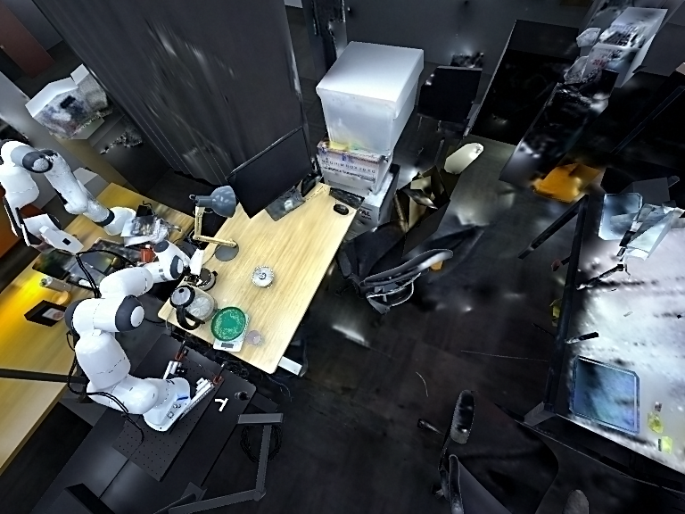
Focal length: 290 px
[INFO] larger camera distance the desk lamp at (x=222, y=206) or the carton at (x=363, y=174): The carton.
[INFO] true width of the white tub at (x=363, y=72): 0.59 m.
[INFO] the black computer monitor at (x=260, y=171) est. width: 0.50 m.
[INFO] true distance the black computer monitor at (x=260, y=171) to the white tub at (x=363, y=72): 0.77 m.
